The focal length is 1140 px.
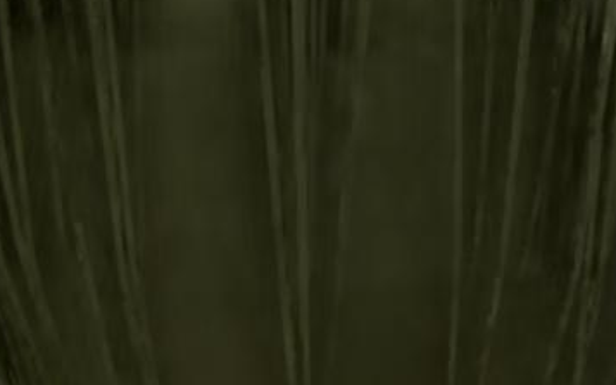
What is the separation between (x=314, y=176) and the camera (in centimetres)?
6.0

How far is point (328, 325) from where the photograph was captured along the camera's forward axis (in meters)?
0.063

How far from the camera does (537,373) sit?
0.064m

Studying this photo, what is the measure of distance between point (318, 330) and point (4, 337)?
0.019 meters

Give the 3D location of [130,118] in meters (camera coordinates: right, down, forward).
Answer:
(-0.009, -0.004, 0.060)

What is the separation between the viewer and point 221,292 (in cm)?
6.3

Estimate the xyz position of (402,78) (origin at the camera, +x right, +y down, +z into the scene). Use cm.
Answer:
(0.5, -0.6, 5.8)

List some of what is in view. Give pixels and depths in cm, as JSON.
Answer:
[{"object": "paint brush", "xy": [413, 182], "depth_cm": 6.0}]

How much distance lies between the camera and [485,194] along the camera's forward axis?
0.060 m

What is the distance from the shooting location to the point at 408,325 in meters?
0.063

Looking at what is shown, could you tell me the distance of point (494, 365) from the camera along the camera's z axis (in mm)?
64

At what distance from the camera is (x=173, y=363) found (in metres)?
0.065
